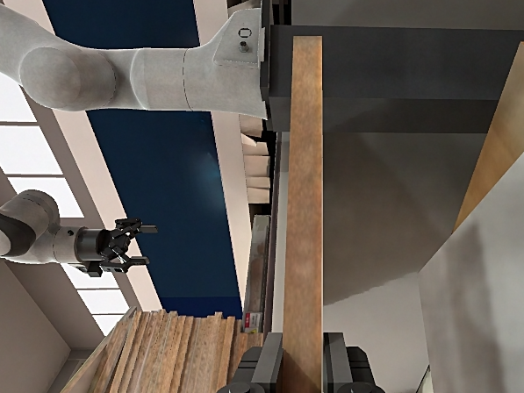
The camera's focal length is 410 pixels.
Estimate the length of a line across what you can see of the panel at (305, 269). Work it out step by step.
Physical size ≈ 1.3 cm
Endpoints: (285, 269), (323, 269)
Size in the image = 323 − 285 = 38 px
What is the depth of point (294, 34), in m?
0.71
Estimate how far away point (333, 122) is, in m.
0.77
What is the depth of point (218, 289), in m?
1.94
